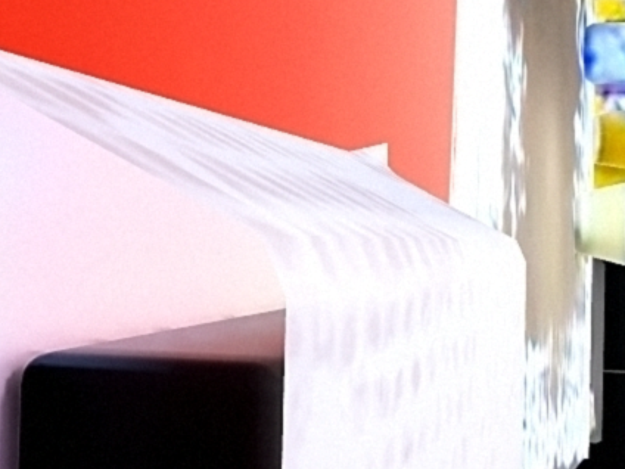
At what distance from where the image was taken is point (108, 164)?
0.576 ft

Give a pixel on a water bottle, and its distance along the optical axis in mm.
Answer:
(609, 59), 1177 mm

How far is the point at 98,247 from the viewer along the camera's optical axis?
17.3cm

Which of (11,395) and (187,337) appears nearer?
(11,395)

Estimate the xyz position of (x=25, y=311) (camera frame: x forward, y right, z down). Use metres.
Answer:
(0.155, -0.036, 0.010)

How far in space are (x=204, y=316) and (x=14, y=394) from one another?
0.207 feet

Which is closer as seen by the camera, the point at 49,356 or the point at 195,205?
the point at 49,356

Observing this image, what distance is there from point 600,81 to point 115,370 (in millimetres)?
1117

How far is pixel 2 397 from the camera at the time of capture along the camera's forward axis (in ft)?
0.492

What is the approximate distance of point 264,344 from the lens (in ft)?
0.537

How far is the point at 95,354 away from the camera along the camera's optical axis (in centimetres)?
14.9

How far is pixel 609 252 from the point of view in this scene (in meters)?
1.090

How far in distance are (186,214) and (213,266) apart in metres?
0.016

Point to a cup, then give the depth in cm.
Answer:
(608, 233), 107.9 cm

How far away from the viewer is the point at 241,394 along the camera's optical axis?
14.0cm

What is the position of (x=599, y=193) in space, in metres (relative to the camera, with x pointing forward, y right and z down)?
(1.096, 0.267, -0.038)

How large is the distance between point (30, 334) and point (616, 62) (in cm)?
109.1

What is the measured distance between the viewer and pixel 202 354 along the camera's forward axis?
0.149 metres

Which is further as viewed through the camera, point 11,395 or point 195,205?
point 195,205
